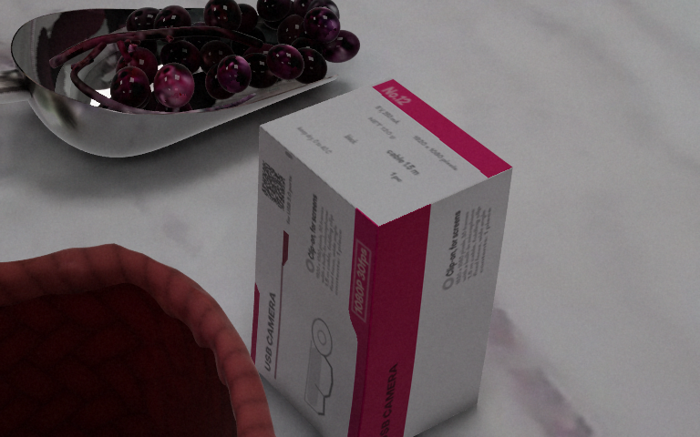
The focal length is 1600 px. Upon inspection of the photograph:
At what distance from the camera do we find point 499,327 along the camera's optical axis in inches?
28.54

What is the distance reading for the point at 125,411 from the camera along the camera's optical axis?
494mm

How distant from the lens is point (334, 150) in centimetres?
61.2

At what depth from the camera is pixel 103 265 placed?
46.9 cm

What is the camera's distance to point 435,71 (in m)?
0.896

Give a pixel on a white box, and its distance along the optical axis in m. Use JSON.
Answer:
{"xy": [407, 248], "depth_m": 0.594}

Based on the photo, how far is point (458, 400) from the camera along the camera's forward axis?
2.207 ft

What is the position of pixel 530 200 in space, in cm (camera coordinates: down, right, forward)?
(-0.9, 9.1, 80.3)

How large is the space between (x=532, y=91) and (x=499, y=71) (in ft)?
0.085

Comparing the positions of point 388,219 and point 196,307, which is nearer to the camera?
point 196,307

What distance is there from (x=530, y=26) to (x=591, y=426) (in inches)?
13.06

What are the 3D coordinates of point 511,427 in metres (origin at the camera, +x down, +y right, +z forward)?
(0.088, 0.068, 0.674)

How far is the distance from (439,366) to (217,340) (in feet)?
0.720

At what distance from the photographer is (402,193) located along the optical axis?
59.3 cm

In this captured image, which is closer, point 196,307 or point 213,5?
point 196,307

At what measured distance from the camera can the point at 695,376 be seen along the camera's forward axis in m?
0.705

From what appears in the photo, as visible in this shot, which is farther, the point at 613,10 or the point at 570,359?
the point at 613,10

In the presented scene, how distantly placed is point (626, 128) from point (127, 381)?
44.1 cm
